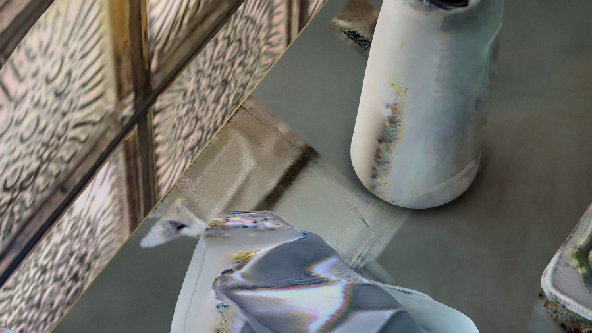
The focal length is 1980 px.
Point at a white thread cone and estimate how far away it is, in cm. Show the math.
Pixel: (407, 149)
Endpoints: (362, 86), (488, 110)
Size in the image = √((488 − 362)² + (110 − 86)²) = 128 px
Physical size ≈ 7.0 cm
Depth = focal length × physical size ÷ size in the image = 1980 × 7.0 ÷ 128 = 108.3 cm
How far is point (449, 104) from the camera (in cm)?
105.3
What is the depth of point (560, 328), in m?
1.025
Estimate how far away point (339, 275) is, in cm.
96.6
